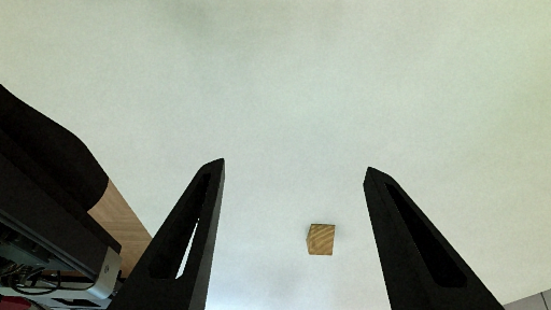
The approach-axis offset between the TCP and the wooden building block near (323, 244) is 13.9 cm.
Measured against the claw, the wooden building block near (323, 244) lies right.
To reach the spot at (2, 234), the hand has to go left.
Measured from the fingertips, the spot at (167, 100) is 11.4 cm away.
Depth-wise, along the approach, the spot at (133, 39) lies in front of the fingers by 7.3 cm.
The lateral move that lines the hand up with the spot at (133, 39) is 7.6 cm left.
To be level with the spot at (2, 234), the gripper must still advance 10.8 cm.
